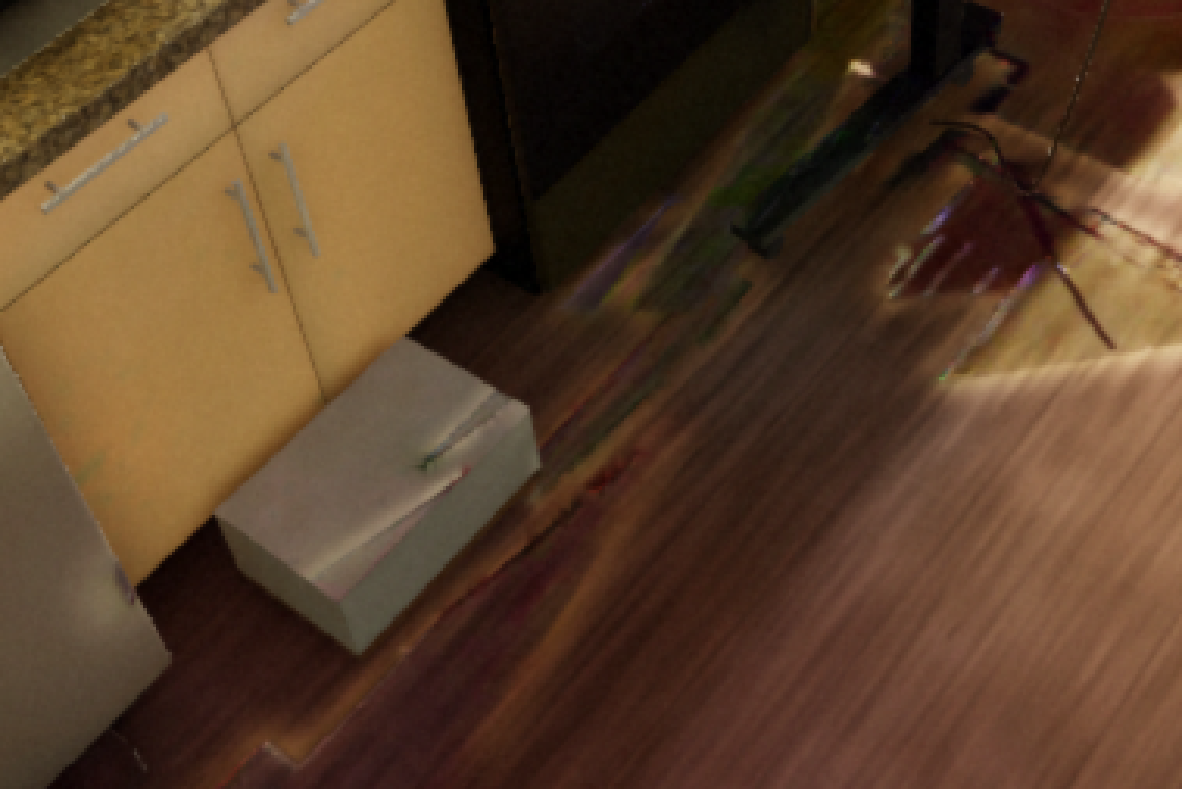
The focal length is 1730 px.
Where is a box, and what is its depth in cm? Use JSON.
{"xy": [397, 509], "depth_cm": 232.2}
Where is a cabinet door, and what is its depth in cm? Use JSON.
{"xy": [341, 138], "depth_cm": 230.9}
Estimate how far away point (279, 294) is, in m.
2.34
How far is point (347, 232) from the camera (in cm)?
240.1
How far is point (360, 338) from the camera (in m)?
2.53
